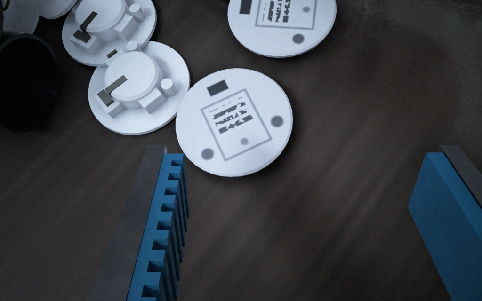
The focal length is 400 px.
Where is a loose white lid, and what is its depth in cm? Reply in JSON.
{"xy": [116, 101], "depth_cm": 14.2}
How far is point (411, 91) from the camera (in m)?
0.139
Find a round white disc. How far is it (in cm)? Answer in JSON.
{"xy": [231, 121], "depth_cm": 13.2}
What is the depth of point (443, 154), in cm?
7.9
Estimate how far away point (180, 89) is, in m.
0.146
